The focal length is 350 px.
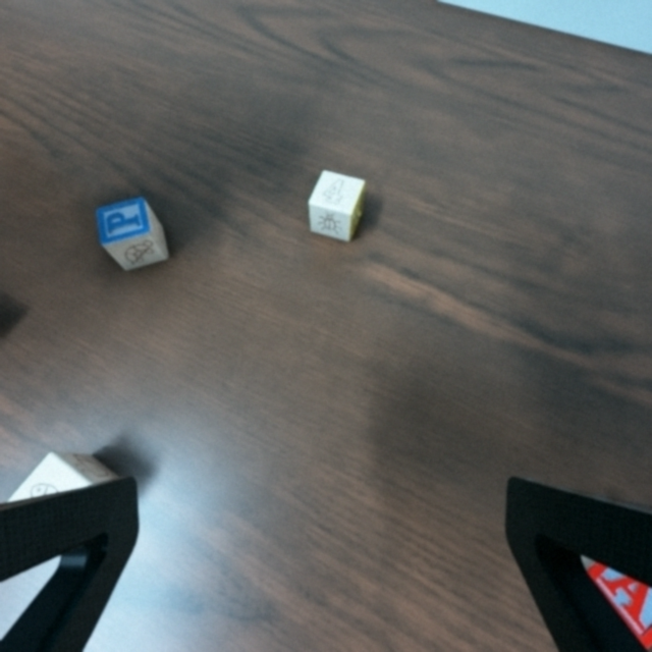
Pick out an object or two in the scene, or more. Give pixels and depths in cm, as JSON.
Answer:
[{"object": "blue block", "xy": [143, 243], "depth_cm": 22.8}]

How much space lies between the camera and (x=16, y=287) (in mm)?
240

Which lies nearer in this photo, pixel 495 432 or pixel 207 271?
pixel 495 432

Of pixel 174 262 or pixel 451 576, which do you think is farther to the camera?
pixel 174 262

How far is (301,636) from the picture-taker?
0.16 meters

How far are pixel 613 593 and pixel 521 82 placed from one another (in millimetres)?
384

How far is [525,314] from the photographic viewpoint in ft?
0.75

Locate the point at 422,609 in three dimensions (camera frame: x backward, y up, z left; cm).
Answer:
(-16.7, -13.5, -4.6)

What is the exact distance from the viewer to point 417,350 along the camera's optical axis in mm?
220

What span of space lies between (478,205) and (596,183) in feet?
0.32

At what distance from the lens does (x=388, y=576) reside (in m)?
0.17

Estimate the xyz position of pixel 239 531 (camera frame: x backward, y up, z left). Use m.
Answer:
(-0.181, -0.106, 0.044)

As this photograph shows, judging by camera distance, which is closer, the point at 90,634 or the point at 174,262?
the point at 90,634

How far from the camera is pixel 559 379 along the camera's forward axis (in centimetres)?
21.2

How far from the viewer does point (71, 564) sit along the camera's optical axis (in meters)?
0.07

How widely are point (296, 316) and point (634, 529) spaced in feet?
0.64

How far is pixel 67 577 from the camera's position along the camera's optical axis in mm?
66

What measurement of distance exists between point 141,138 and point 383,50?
244mm
